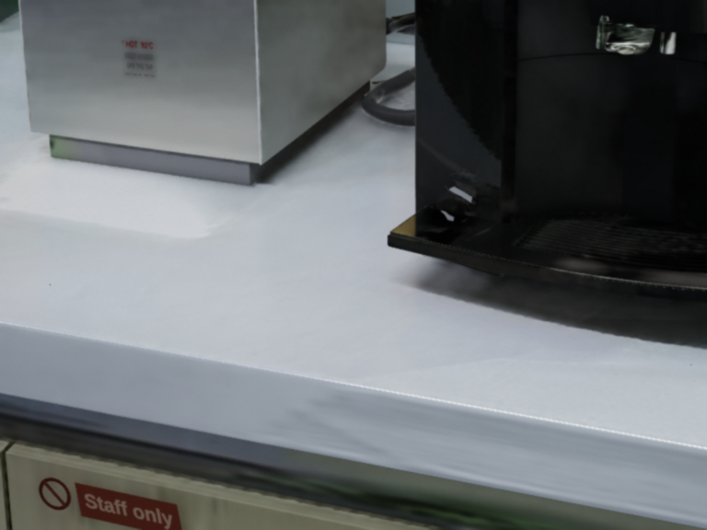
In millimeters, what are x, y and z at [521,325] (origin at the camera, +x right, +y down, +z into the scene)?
(95, 34, 1070)

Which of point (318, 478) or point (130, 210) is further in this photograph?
point (130, 210)

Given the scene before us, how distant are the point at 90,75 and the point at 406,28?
11.53 inches

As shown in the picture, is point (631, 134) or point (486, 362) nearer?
point (486, 362)

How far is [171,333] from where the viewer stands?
106.2cm

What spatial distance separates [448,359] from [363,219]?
20.9 centimetres

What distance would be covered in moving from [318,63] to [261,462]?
35.2cm

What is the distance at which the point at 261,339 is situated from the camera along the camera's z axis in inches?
41.54

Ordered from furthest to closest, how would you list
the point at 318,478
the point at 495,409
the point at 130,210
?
the point at 130,210, the point at 318,478, the point at 495,409

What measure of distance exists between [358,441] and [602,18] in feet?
0.864

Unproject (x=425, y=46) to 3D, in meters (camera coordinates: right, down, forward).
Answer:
(0.042, -0.128, 1.100)

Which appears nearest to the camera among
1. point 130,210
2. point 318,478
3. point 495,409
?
point 495,409

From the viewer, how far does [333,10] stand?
1.339 metres

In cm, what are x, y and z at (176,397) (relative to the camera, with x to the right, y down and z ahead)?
(-9.9, 7.4, 105.1)

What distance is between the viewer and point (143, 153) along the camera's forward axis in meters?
1.293

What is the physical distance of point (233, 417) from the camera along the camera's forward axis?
1.041 metres

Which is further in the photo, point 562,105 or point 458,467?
point 562,105

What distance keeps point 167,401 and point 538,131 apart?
0.265m

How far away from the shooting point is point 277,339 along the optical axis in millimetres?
1055

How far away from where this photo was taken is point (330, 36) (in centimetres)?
133.9

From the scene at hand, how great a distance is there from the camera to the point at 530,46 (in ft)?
3.522

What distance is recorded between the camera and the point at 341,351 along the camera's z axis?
1040mm

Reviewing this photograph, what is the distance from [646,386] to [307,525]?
0.687ft
